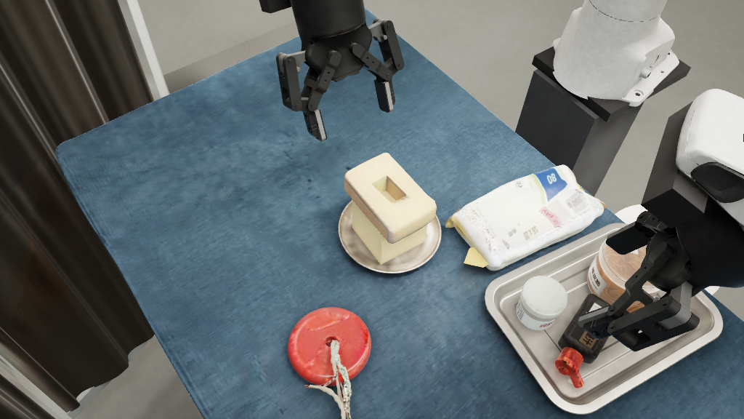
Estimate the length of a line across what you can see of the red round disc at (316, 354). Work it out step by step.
Real span ≈ 9.2 cm
Edge pixels: (287, 346), (362, 368)
Span in the image = sqrt((362 - 287)^2 + (368 - 346)^2) = 78 px
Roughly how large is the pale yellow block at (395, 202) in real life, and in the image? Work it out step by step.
Real span ≈ 11.1 cm
Edge pixels: (362, 163), (418, 230)
Span in the image = sqrt((418 - 362)^2 + (230 - 163)^2) = 87 px
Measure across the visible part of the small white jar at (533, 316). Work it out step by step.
Real span ≈ 4.5 cm
Edge pixels: (516, 307), (550, 325)
Span in the image = sqrt((550 - 516)^2 + (325 - 307)^2) = 38 px
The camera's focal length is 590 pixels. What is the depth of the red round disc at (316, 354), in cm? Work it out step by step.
Distance = focal length * real span / span in the image = 590 * 9.2 / 78 = 69.6 cm
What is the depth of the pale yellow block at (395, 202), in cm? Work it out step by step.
Distance = focal length * real span / span in the image = 590 * 11.1 / 87 = 75.3 cm
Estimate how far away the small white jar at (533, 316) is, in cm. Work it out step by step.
Distance = focal length * real span / span in the image = 590 * 4.5 / 38 = 69.9 cm
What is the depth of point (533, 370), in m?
0.674
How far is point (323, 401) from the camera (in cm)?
66.6
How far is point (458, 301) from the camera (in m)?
0.746
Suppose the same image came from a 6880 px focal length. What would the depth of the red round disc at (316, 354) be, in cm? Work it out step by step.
Distance = focal length * real span / span in the image = 6880 * 9.2 / 78 = 811.5 cm
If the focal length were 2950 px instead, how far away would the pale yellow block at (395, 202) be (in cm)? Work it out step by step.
Distance = focal length * real span / span in the image = 2950 * 11.1 / 87 = 376.4 cm
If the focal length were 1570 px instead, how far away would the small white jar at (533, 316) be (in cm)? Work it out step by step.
Distance = focal length * real span / span in the image = 1570 * 4.5 / 38 = 185.9 cm
